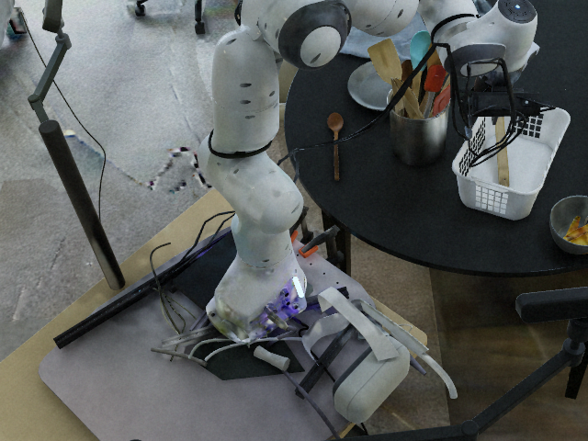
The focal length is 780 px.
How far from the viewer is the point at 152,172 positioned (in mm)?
3023

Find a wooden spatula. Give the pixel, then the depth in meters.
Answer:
[383, 51], 1.782 meters

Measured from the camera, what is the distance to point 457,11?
4.664 ft

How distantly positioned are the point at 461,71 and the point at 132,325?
2.844 feet

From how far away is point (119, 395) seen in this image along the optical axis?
1580 mm

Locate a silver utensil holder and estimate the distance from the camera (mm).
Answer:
[413, 139], 1799 mm

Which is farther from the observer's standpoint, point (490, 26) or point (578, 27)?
point (578, 27)

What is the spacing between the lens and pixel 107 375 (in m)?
1.613

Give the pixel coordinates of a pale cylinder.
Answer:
(279,363)

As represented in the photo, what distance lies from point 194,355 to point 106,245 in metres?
0.300

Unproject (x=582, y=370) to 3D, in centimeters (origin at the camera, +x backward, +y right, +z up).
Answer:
(-212.2, 78.7, -41.0)

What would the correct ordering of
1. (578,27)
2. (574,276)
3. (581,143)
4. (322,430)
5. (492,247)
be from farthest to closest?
1. (574,276)
2. (578,27)
3. (581,143)
4. (492,247)
5. (322,430)

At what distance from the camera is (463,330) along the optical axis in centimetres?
242.9

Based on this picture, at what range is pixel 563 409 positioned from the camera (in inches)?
87.80

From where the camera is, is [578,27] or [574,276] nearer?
[578,27]

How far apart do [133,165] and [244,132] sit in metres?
1.873

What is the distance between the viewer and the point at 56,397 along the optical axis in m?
1.608

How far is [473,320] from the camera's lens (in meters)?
2.448

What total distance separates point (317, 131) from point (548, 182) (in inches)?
22.78

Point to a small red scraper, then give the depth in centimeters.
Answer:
[432, 84], 176.6 centimeters

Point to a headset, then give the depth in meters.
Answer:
(378, 360), 1.446 meters

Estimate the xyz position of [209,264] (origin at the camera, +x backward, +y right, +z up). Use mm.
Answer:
(-1725, -187, -97)
